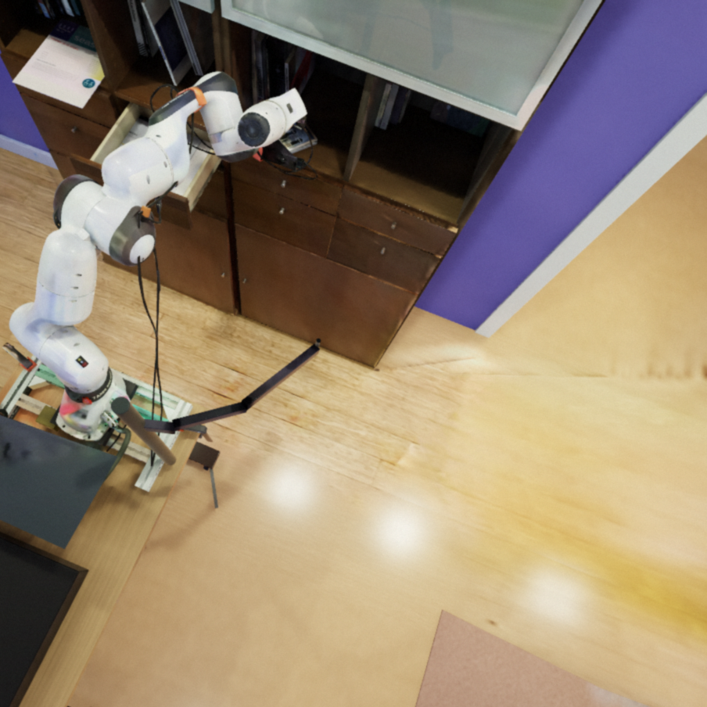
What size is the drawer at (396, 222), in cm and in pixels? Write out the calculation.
Real size ≈ 34.8 cm
Endpoints: (340, 200), (450, 243)
Apparent size = √((450 − 340)² + (243 − 200)²) = 118 px
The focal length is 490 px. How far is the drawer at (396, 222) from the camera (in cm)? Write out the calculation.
Distance from the camera = focal length × real size / apparent size = 490 × 34.8 / 118 = 144.5 cm
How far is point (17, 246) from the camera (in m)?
2.44
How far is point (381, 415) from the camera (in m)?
2.36
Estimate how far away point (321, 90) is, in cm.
149.7
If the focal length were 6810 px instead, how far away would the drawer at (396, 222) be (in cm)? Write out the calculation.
Distance from the camera = focal length × real size / apparent size = 6810 × 34.8 / 118 = 2008.4 cm
